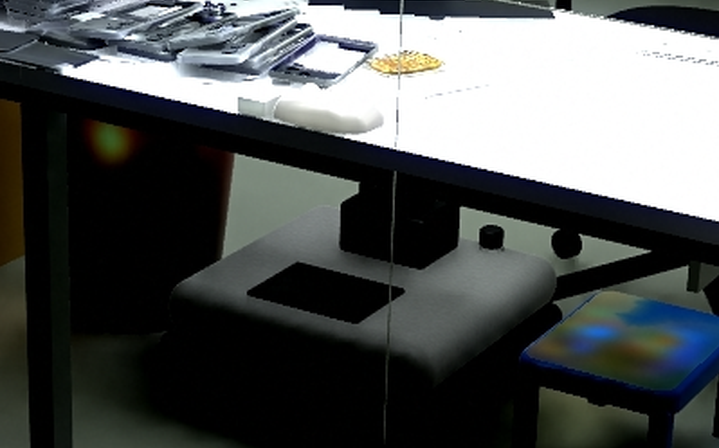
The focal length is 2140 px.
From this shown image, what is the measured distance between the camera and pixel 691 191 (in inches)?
85.50

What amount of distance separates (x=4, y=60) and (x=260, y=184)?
1802mm

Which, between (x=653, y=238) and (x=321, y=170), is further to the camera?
(x=321, y=170)

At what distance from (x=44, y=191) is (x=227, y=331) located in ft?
2.50

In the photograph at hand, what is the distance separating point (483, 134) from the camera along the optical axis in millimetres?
2319

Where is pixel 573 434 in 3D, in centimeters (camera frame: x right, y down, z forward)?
(33.1, 32.6, 331.4)

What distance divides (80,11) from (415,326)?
2.563ft

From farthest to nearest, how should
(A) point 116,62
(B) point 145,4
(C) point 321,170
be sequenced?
(B) point 145,4 > (A) point 116,62 > (C) point 321,170

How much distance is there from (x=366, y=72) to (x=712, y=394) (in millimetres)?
1191

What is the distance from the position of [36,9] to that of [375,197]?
3.023 feet

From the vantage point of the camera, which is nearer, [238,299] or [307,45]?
[307,45]

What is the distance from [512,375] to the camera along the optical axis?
3.51m

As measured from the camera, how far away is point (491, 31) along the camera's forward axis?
2.69 meters

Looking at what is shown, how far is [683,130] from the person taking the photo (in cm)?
235.1

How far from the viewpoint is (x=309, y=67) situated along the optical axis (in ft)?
8.29

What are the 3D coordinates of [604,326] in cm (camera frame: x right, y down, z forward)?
(36.9, 15.5, 323.2)

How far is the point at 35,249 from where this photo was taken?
261.4cm

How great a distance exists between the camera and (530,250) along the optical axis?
4.01m

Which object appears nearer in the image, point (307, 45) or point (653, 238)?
point (653, 238)

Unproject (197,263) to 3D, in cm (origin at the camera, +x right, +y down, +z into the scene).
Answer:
(-27.4, 6.7, 360.4)

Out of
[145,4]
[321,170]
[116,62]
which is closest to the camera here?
[321,170]

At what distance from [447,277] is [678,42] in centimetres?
82.2

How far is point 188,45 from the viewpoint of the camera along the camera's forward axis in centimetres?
251.0
